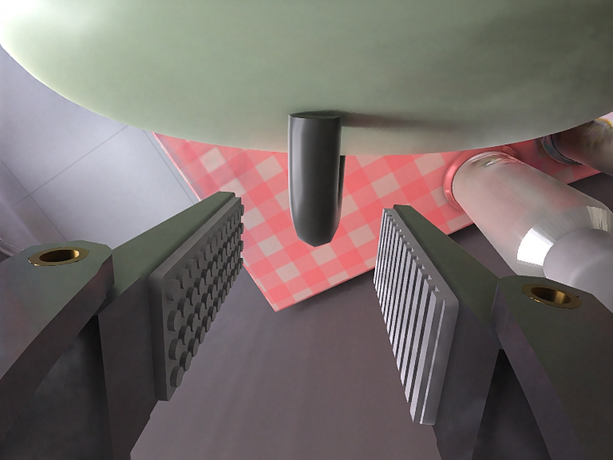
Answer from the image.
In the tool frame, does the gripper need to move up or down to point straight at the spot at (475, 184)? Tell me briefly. The gripper should go down.
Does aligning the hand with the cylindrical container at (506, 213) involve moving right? Yes.
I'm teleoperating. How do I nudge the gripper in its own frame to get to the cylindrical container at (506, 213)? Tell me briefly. You'd move 18.7cm to the right, 6.4cm down and 28.1cm forward.
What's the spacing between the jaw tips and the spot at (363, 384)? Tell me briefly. The fingertips are 41.3cm from the spot at (363, 384).
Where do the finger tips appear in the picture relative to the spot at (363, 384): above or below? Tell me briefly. The finger tips appear above the spot at (363, 384) in the picture.
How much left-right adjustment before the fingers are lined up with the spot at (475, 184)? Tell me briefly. 19.6cm to the right or so.
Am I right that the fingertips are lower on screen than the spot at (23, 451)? No.
